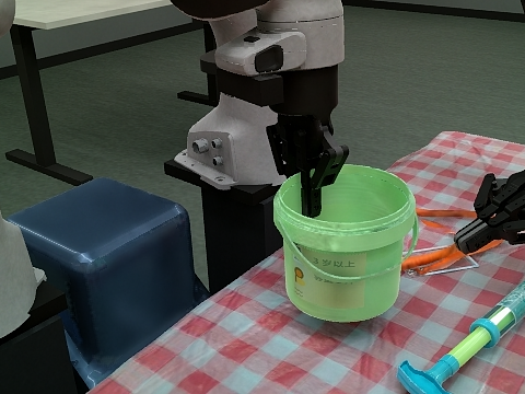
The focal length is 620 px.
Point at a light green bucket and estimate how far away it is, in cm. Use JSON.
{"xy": [343, 255], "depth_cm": 60.1}
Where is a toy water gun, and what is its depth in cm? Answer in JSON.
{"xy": [504, 314], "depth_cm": 65.7}
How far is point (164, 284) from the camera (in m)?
0.90
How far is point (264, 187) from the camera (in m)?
0.97
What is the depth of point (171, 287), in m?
0.91
